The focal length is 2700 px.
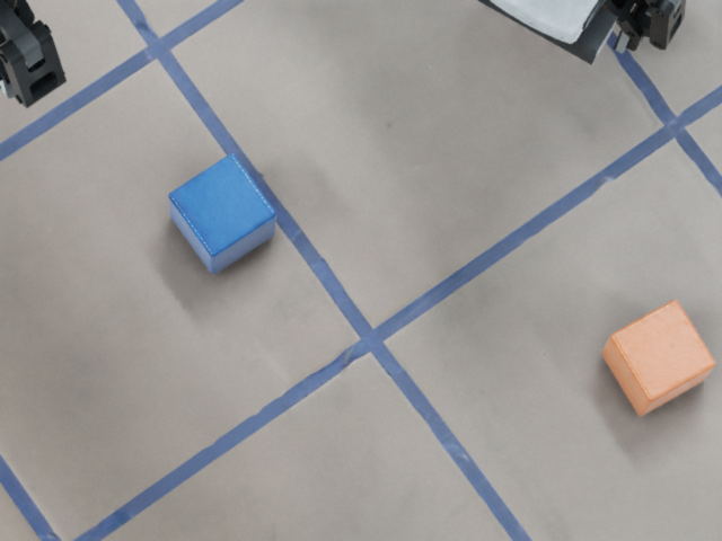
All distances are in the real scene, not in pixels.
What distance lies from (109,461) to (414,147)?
0.28 metres

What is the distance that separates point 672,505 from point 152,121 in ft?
1.36

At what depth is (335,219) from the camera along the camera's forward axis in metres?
1.74

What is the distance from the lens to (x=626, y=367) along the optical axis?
1.68 metres

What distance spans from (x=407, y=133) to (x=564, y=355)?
178mm

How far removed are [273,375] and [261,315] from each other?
1.59 inches

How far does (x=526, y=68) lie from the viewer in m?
1.77

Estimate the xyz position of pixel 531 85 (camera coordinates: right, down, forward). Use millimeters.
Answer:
(112, -121, 1769)

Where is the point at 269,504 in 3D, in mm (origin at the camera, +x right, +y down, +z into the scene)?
(-58, 147, 1692)

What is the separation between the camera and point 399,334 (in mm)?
1723

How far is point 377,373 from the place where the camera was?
5.629ft

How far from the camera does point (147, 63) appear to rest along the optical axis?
1761 millimetres

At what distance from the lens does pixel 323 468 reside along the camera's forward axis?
1.70 metres

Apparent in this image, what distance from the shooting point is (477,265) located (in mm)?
1736
